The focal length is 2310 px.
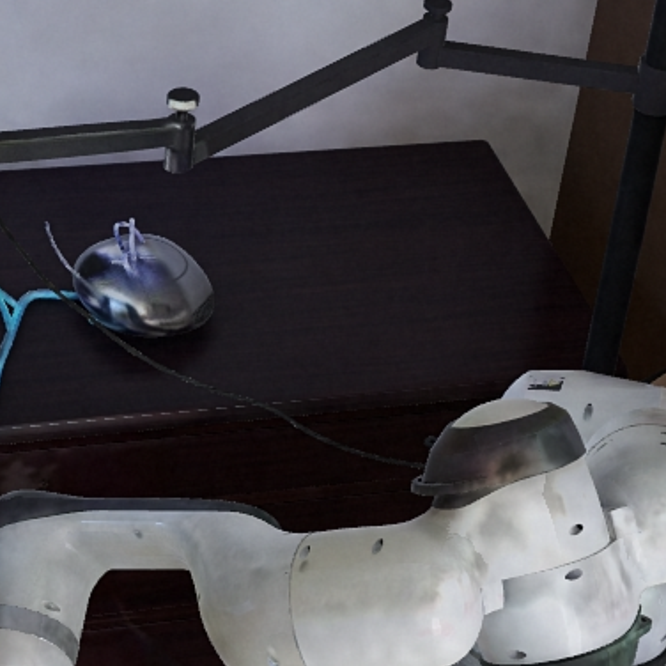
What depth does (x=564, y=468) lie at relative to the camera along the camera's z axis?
1565mm

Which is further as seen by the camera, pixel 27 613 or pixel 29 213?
pixel 29 213

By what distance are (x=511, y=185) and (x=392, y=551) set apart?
4.754 ft

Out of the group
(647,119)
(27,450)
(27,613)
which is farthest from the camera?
(27,450)

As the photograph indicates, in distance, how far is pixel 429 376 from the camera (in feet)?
8.524

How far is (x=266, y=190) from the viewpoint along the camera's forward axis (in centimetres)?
285.6

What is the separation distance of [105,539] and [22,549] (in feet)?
0.202

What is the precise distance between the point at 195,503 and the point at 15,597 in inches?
5.81

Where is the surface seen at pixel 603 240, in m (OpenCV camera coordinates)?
(0.346, -0.119, 2.965)

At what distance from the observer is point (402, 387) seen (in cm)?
258.0

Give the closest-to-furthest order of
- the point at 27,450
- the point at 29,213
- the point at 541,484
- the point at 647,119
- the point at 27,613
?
1. the point at 541,484
2. the point at 27,613
3. the point at 647,119
4. the point at 27,450
5. the point at 29,213

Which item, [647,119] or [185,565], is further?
[647,119]

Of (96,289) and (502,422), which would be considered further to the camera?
(96,289)

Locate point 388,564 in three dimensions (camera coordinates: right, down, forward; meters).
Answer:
(0.037, 0.152, 1.522)

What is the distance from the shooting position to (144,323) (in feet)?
8.397

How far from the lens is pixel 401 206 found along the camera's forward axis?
2.861m

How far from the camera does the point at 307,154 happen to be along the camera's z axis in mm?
2929

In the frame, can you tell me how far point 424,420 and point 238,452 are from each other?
0.216m

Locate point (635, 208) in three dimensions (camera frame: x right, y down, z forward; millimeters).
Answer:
(301, -124, 2307)

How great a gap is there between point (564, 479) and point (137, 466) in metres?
1.054

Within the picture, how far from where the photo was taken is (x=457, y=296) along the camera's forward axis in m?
2.724

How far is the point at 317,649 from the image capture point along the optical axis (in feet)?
5.026

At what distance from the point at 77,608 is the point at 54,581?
0.028 meters
